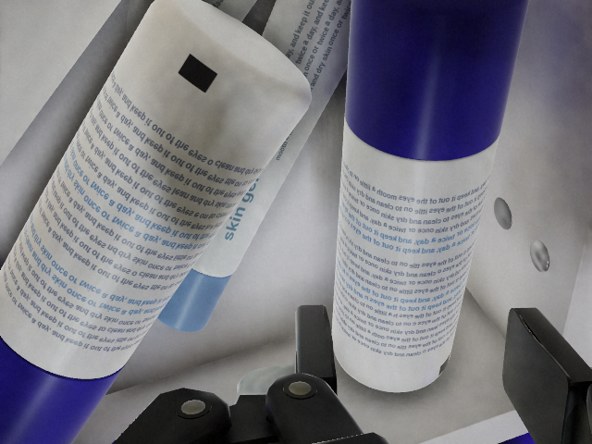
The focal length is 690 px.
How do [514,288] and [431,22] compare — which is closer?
[431,22]

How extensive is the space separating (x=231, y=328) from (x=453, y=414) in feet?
0.234

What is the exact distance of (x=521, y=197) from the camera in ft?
0.602

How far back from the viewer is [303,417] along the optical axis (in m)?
0.112

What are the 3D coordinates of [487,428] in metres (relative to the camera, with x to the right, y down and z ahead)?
(0.056, 0.060, 0.200)

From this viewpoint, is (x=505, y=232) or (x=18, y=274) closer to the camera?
(x=18, y=274)

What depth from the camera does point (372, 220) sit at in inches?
6.49

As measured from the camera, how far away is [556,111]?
157 millimetres

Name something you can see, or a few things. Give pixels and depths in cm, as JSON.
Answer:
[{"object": "white cylindrical container", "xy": [98, 219], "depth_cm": 13.6}, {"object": "white bottle", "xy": [399, 229], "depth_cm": 16.2}]

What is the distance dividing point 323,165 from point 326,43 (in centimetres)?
3.8

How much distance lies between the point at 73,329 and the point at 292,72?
72mm

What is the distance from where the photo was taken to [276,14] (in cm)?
15.3

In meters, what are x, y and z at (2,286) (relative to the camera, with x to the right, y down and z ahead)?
(-0.065, 0.014, 0.153)

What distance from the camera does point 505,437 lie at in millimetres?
207

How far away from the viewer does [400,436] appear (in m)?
0.195

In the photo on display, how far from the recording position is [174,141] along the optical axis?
12.8 centimetres

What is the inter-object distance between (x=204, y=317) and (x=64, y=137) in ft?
0.197

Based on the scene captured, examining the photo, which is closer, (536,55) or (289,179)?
(536,55)
